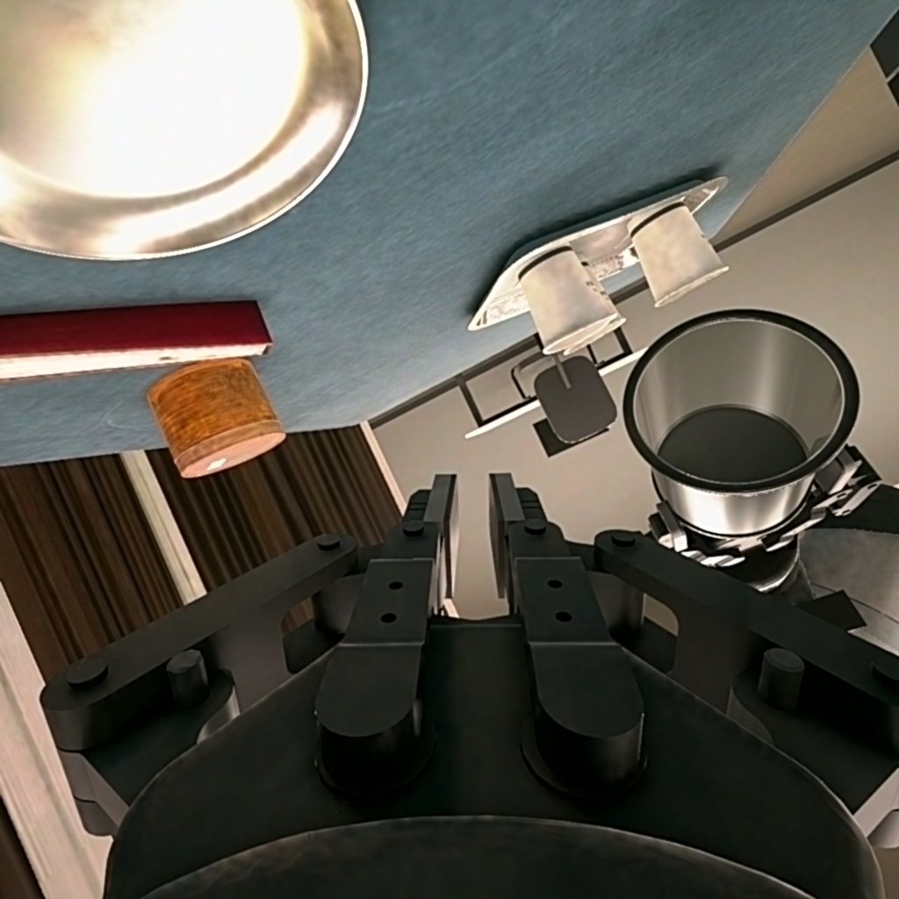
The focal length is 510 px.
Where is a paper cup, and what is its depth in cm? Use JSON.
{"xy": [558, 288], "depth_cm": 45.6}
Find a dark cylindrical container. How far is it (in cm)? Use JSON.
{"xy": [732, 474], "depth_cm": 29.8}
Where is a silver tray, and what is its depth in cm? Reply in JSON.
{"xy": [613, 255], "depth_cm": 62.6}
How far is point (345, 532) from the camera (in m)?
1.19
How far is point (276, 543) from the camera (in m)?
1.08
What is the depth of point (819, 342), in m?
0.22
